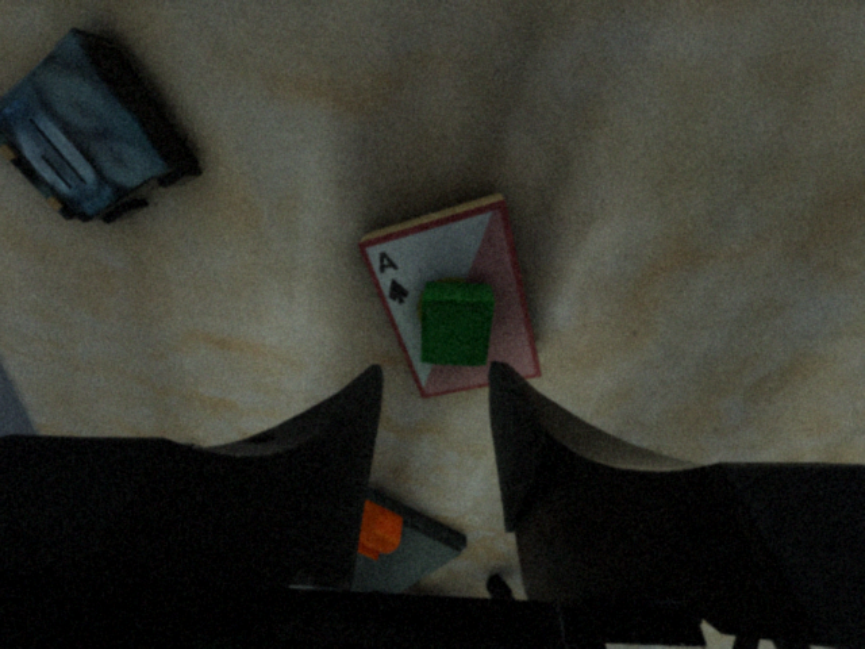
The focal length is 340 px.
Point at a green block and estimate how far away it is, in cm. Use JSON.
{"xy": [446, 307], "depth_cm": 13.8}
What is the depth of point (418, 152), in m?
0.15
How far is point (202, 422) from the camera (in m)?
0.24
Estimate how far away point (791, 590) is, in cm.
2.7
